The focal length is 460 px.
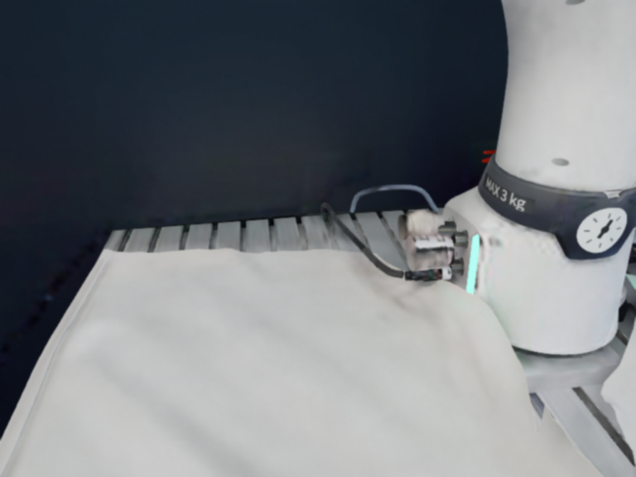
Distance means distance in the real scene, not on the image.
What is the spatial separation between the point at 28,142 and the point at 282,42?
0.36m

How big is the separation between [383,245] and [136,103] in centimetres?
37.1

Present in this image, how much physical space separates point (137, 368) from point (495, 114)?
22.77 inches

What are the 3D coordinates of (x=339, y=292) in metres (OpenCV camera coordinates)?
(0.023, 0.060, 0.510)

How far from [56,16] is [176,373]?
44.1cm

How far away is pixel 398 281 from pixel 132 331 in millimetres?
278

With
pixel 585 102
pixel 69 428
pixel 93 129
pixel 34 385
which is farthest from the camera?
pixel 93 129

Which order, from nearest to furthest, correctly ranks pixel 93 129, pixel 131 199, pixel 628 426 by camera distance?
pixel 628 426
pixel 93 129
pixel 131 199

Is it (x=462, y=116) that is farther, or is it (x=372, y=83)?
(x=462, y=116)

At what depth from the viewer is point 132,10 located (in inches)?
21.59

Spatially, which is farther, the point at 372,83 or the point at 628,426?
the point at 372,83

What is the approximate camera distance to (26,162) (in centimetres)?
61.7

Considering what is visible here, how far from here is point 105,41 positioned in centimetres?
56.1

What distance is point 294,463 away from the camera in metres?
0.33

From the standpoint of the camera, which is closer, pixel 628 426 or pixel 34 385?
pixel 628 426

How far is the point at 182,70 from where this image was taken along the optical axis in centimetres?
58.8

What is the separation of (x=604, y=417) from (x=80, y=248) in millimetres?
677

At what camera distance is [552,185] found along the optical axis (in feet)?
1.10

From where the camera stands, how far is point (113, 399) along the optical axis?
372mm

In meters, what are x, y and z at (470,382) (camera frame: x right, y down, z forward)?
(0.126, 0.118, 0.379)

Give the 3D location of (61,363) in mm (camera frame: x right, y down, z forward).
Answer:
(-227, 111, 409)

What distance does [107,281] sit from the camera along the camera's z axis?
534 millimetres

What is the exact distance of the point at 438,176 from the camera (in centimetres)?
71.1
